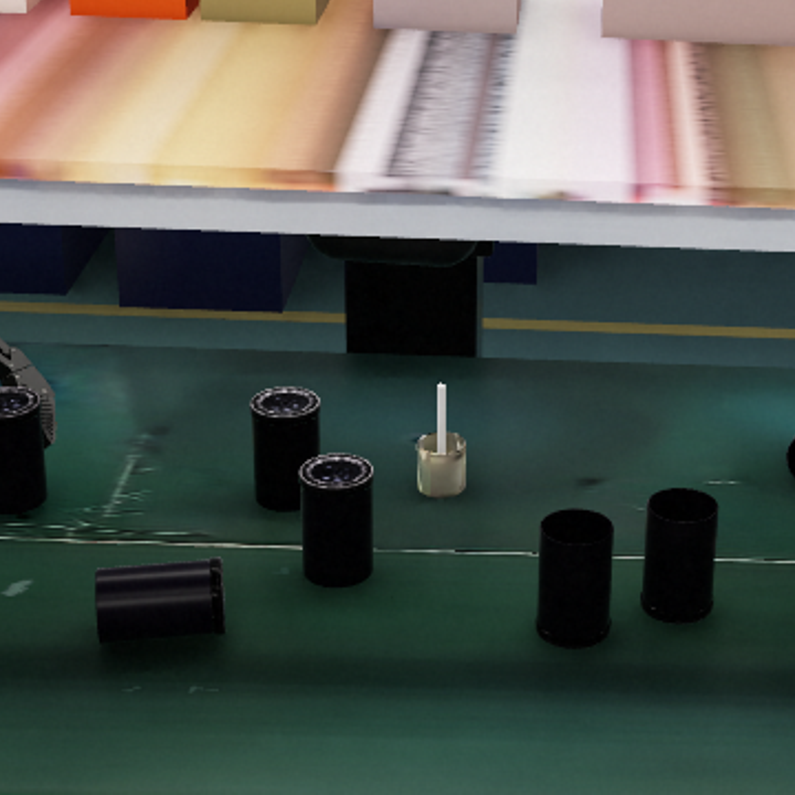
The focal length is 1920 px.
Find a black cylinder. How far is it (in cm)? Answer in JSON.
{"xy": [575, 575], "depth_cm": 155.8}
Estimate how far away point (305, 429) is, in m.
1.75
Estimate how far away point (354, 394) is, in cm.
200.3
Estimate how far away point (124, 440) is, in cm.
188.2
